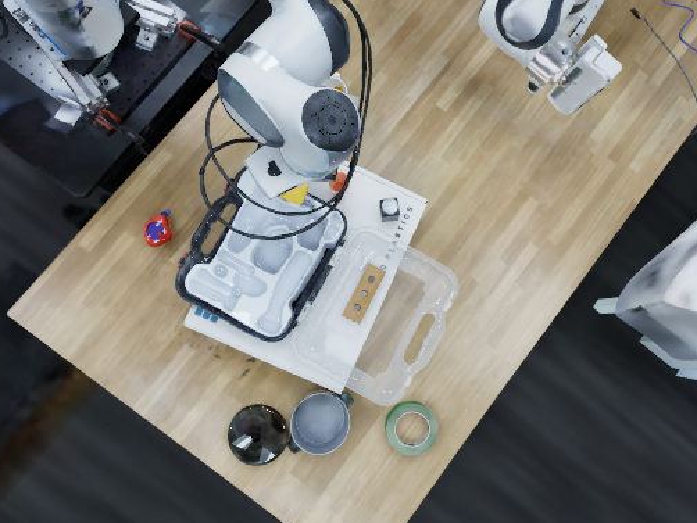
is the green tape roll @ x=420, y=444 thinner than 200 millimetres across
Answer in JSON.
=> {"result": true}
is the grey pot thinner than 200 millimetres across
Answer in JSON.
=> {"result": true}
is the black toy pot lid thinner than 200 millimetres across
Answer in JSON.
=> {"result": true}
Please report the distance between the lens and the toolcase. (in millimetres) Answer in JSON.
=> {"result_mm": 1078}
